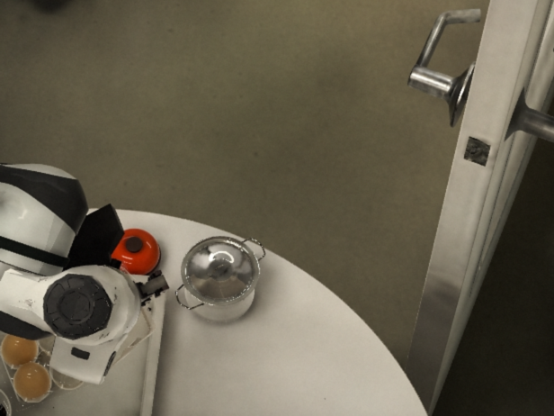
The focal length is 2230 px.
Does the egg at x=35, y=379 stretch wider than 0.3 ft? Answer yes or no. No
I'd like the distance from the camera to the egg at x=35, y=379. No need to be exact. 9 ft
